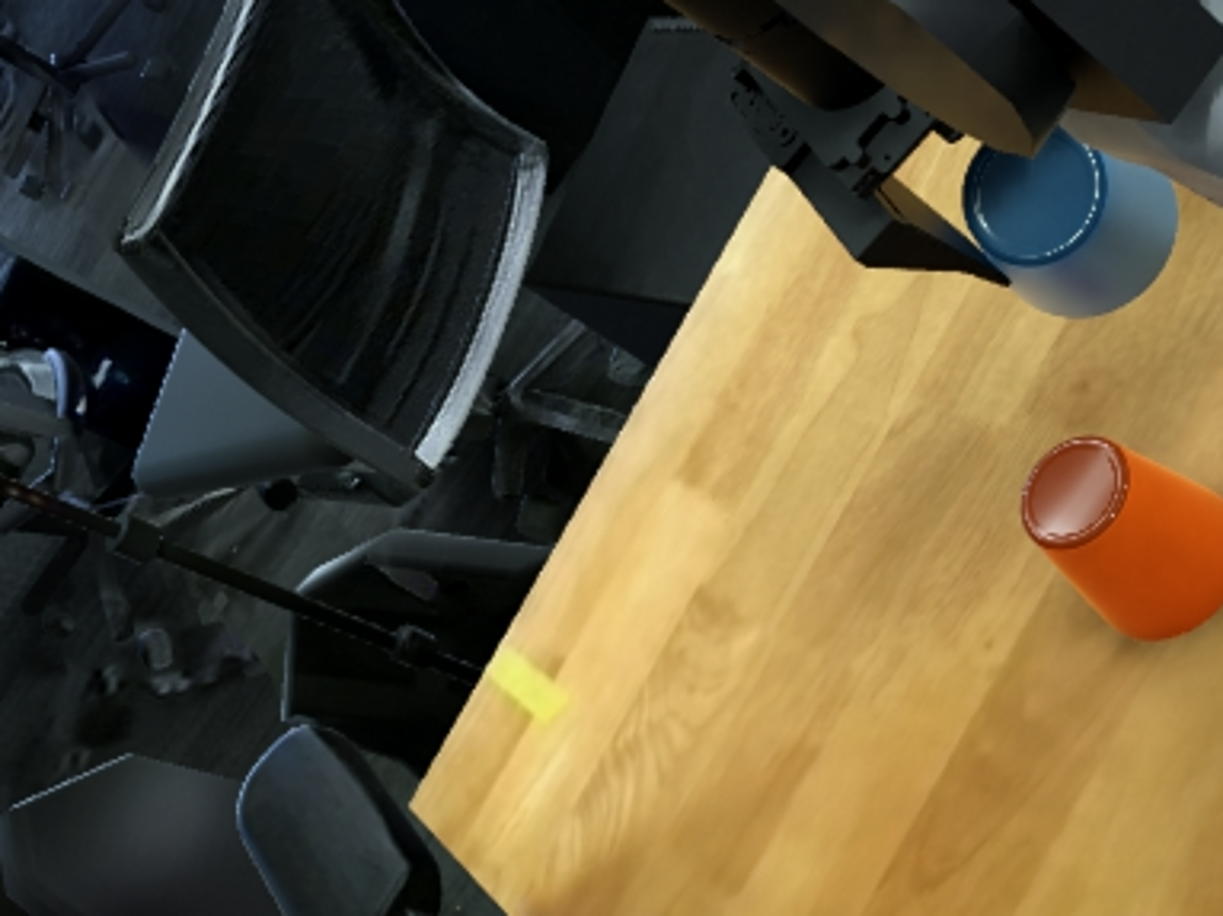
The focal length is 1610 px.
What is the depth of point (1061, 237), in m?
0.583
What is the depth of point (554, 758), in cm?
99.0
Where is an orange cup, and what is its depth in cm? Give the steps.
Position in the image: (1125, 525)
Opposite edges: (1053, 450), (1216, 612)
Apparent size = √((1216 - 1053)² + (612 - 450)²) = 230 px
Actual size ≈ 10.4 cm
Depth = focal length · actual size / apparent size = 1610 · 10.4 / 230 = 72.8 cm
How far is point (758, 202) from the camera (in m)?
1.069
